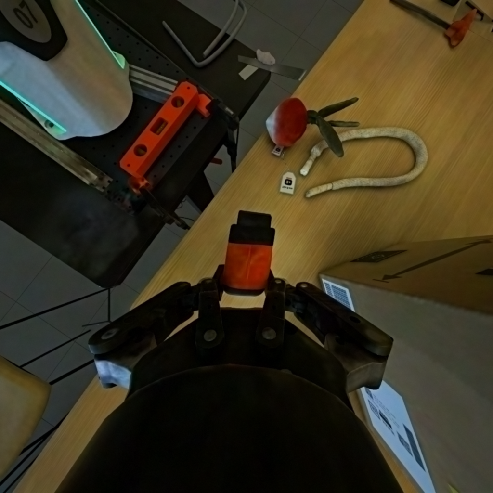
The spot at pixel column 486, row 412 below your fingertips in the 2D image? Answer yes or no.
Yes

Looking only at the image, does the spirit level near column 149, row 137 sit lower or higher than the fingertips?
Higher

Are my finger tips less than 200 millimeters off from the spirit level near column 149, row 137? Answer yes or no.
No

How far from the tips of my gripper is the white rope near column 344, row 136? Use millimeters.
399 millimeters

